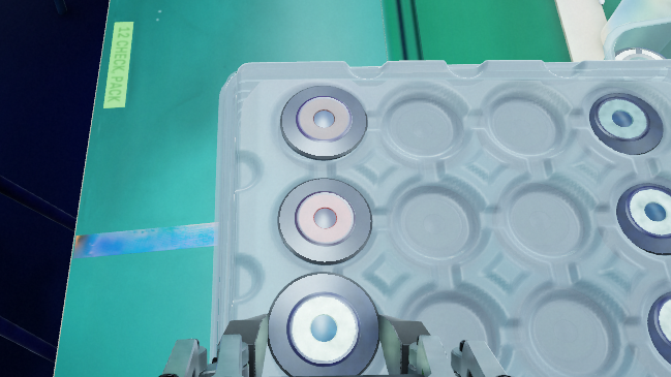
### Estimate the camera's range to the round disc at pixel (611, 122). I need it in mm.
roughly 310 mm

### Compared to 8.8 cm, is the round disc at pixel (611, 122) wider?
no

